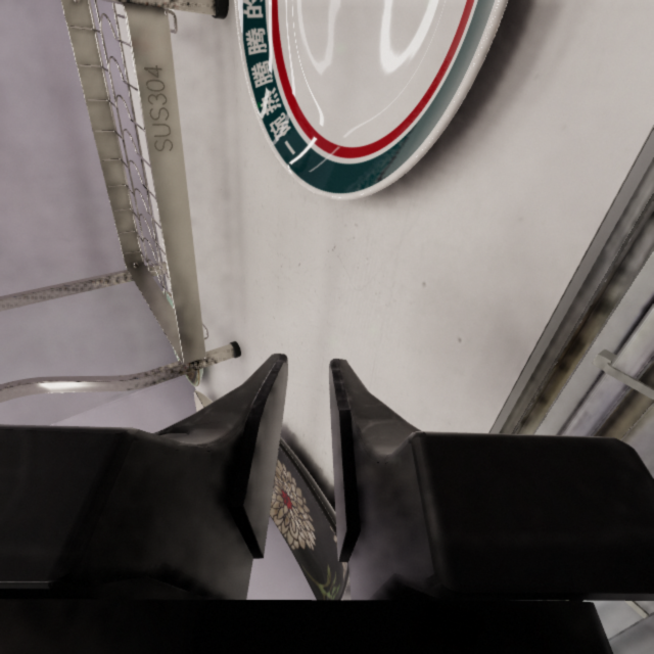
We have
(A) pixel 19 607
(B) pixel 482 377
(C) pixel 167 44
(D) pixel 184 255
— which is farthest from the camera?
(D) pixel 184 255

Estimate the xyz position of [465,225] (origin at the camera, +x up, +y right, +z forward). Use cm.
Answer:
(5.1, 6.9, 18.9)

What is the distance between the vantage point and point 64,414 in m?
0.883

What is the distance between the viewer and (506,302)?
0.184 meters

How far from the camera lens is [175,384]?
1001 mm

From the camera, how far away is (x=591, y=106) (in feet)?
0.442

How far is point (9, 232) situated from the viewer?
2.111 ft

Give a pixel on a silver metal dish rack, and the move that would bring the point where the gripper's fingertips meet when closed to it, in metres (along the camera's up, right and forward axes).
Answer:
(148, 54), offset (0.219, -0.130, 0.148)

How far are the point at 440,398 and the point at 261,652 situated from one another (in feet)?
0.751

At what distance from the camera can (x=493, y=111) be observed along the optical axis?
0.162 metres

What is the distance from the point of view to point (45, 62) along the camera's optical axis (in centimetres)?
56.3

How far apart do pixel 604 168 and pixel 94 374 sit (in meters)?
0.989

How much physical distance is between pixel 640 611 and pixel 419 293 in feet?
0.607

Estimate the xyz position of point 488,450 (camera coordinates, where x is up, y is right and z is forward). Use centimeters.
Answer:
(-1.1, 1.5, 3.4)

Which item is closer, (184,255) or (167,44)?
(167,44)

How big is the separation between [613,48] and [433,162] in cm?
8.0

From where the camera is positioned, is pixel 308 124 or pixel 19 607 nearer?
pixel 19 607

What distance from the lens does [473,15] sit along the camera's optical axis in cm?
14.3
